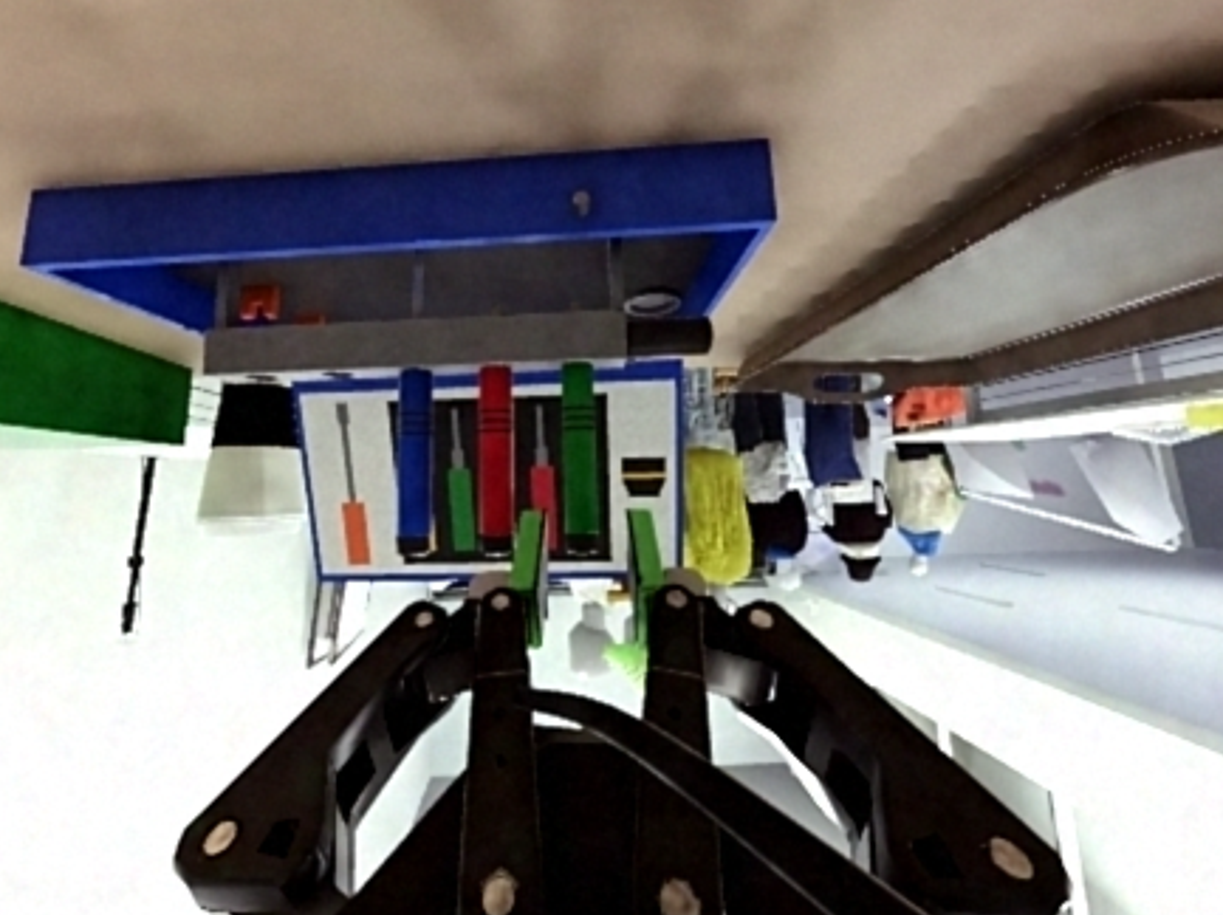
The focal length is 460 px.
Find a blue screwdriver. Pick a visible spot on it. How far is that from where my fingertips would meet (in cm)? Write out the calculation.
Where the fingertips would meet: pixel (587, 535), depth ≈ 16.2 cm
Blue screwdriver: pixel (419, 410), depth ≈ 18.8 cm
Ahead = object depth - fingertip depth = 18.8 - 16.2 = 2.6 cm
Right of the fingertips ≈ -6.6 cm
Down from the fingertips ≈ -4.3 cm
Straight-line distance = sqrt(ahead^2 + right^2 + down^2) = sqrt(2.6^2 + (-6.6)^2 + (-4.3)^2) = 8.3 cm
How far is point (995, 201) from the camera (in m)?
0.21
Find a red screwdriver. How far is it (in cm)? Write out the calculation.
Pixel: (490, 523)
Edges: (497, 364), (497, 555)
Size in the image = 555 - 364 = 191 px
True size ≈ 7.5 cm
Distance from the camera = focal length * true size / size in the image = 460 * 7.5 / 191 = 18.1 cm
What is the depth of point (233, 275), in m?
0.20
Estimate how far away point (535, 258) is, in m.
0.26
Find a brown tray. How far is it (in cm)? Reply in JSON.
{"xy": [1122, 230], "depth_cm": 24.8}
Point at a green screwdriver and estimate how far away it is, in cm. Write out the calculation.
Pixel: (583, 427)
Edges: (576, 361), (582, 553)
Size in the image = sqrt((582 - 576)^2 + (553 - 361)^2) = 192 px
True size ≈ 7.4 cm
Distance from the camera = focal length * true size / size in the image = 460 * 7.4 / 192 = 17.7 cm
